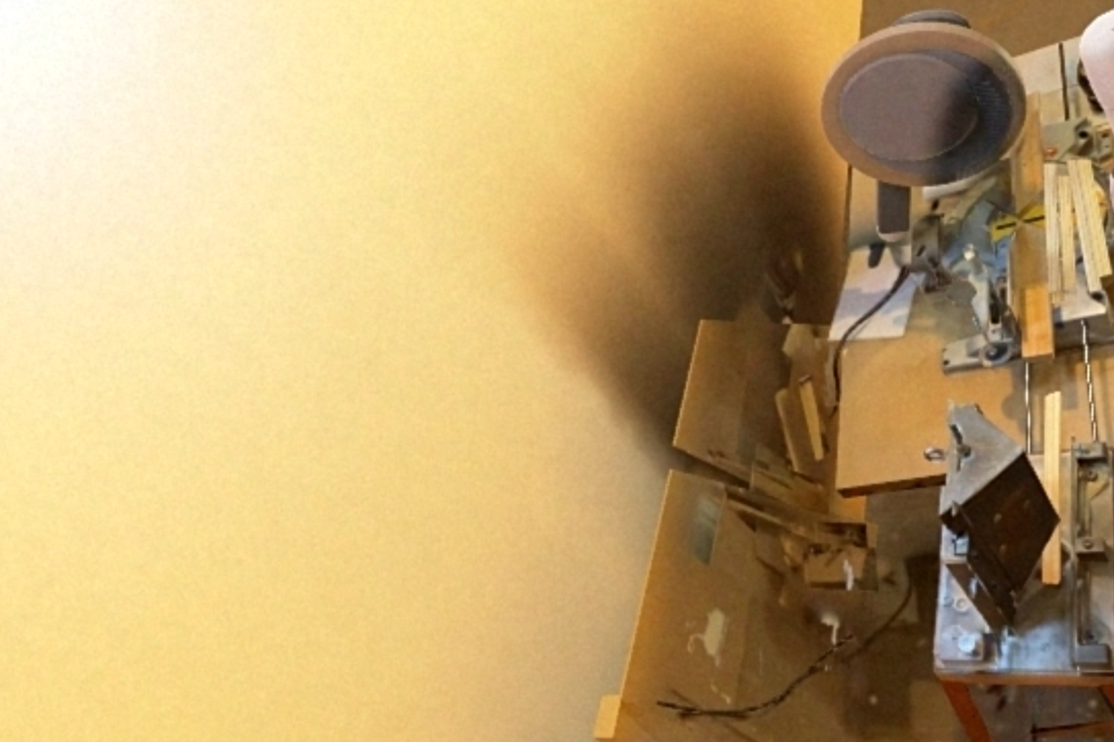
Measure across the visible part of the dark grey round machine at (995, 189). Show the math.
Actual size ≈ 65.2 cm
Edges: (907, 16), (1091, 375)
Size in the image = √((1091 - 907)² + (375 - 16)²) = 403 px
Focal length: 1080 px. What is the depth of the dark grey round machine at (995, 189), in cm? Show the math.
Depth = focal length × actual size / size in the image = 1080 × 65.2 / 403 = 174.7 cm
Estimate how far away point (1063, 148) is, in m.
2.079
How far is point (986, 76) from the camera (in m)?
1.733
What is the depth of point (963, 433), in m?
1.371
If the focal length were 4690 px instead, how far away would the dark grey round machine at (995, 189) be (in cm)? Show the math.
Depth = focal length × actual size / size in the image = 4690 × 65.2 / 403 = 758.8 cm
